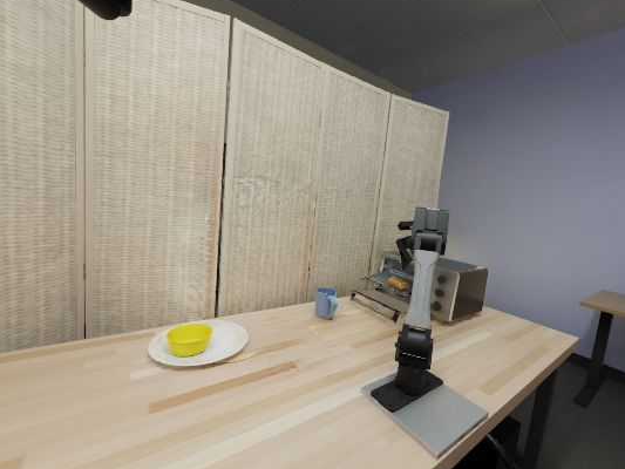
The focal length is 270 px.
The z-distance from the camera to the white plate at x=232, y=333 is 0.885m.
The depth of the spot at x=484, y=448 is 0.934m.
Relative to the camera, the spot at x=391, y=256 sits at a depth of 1.312m.
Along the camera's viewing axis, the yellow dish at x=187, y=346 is 0.744m out.
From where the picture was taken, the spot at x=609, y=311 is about 1.568m away.
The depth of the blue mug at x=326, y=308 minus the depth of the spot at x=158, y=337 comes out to 0.211m.
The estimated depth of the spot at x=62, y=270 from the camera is 0.895m.
